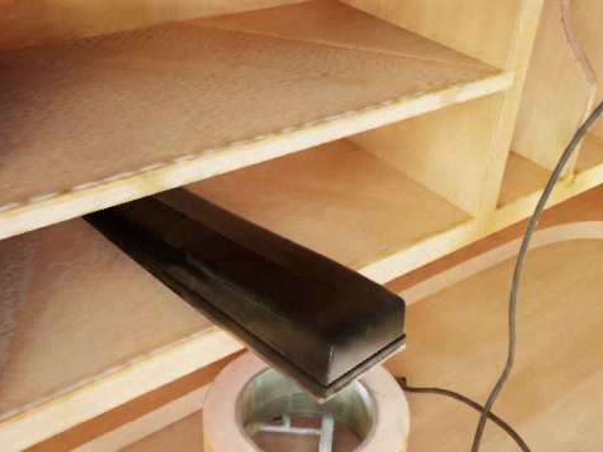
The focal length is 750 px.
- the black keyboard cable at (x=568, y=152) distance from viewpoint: 13.1 inches
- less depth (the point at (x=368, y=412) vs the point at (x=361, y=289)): The point at (x=361, y=289)
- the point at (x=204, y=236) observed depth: 13.3 inches
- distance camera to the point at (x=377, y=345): 11.4 inches
